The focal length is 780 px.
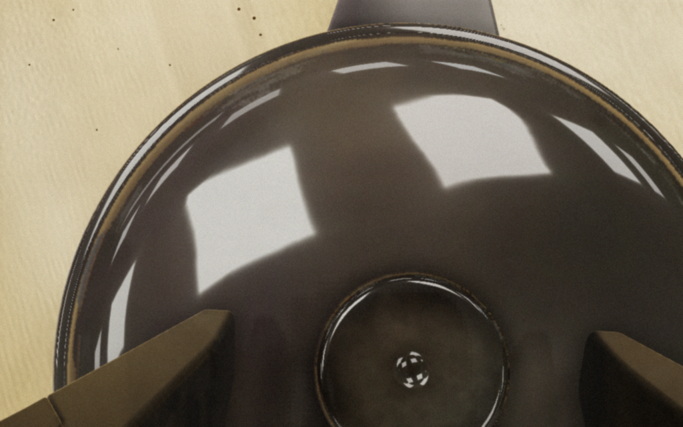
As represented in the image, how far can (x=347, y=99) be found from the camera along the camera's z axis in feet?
0.433

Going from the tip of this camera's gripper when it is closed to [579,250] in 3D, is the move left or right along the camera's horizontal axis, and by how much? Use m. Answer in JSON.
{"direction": "right", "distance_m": 0.029}

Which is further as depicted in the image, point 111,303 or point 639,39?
point 639,39

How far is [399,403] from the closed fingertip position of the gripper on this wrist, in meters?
0.007

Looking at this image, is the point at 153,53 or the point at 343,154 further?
the point at 153,53

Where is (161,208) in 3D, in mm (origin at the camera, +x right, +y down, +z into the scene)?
(-30, -1, 131)

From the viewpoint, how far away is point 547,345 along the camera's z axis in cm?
12.4

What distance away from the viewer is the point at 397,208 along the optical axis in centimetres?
12.7

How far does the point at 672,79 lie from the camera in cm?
20.6

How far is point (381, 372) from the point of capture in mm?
107

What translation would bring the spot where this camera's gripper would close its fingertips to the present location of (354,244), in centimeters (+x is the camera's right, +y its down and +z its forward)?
(-0.7, -1.5, 1.6)

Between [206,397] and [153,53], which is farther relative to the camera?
[153,53]

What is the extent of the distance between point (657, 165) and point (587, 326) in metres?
0.030

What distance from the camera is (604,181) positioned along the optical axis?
0.129 metres

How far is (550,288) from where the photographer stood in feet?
0.410

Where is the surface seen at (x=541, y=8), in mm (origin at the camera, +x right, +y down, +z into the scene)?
(54, -55, 209)

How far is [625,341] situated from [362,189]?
0.156 feet

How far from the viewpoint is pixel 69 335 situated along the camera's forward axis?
0.134m

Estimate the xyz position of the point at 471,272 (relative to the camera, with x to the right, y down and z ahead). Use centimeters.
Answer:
(2.1, 0.9, 12.5)

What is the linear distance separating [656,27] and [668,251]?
0.337 ft

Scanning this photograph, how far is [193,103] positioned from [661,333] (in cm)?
8.8

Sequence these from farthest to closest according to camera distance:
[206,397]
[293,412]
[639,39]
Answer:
[639,39]
[293,412]
[206,397]

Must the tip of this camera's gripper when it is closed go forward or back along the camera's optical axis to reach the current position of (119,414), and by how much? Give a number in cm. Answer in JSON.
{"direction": "back", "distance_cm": 3.8}

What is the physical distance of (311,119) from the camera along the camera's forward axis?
13.2cm

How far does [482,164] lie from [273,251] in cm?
3.7

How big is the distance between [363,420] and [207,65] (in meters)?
0.129

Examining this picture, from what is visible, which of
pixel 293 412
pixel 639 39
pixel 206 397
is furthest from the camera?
pixel 639 39
